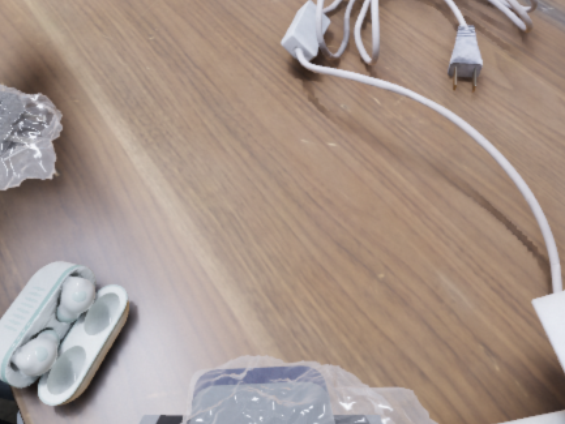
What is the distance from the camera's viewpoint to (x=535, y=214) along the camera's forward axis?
10.46 inches

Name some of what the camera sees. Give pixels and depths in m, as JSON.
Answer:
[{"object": "white cable", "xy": [471, 60], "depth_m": 0.347}, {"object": "earbud", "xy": [41, 354], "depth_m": 0.214}]

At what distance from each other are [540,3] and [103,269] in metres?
0.408

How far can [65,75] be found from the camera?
0.338m

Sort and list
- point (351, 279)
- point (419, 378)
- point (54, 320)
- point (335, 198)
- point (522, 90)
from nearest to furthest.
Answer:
point (54, 320)
point (419, 378)
point (351, 279)
point (335, 198)
point (522, 90)

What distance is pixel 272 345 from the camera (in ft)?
0.833

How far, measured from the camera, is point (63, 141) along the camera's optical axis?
12.14 inches

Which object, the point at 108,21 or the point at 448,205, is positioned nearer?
the point at 448,205

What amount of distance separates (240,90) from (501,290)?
20.7 centimetres

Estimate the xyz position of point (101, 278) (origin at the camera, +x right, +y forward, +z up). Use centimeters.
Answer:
(-10.0, 26.4, -3.6)

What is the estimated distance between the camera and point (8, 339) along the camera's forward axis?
8.62 inches

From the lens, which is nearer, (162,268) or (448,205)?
(162,268)

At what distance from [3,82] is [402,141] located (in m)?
0.285

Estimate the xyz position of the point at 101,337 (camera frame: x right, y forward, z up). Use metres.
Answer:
(-0.087, 0.233, -0.060)

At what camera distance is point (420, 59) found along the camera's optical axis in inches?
14.56

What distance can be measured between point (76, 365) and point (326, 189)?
0.169 meters

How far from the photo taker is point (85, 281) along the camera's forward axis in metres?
0.233

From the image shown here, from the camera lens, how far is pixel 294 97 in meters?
0.342
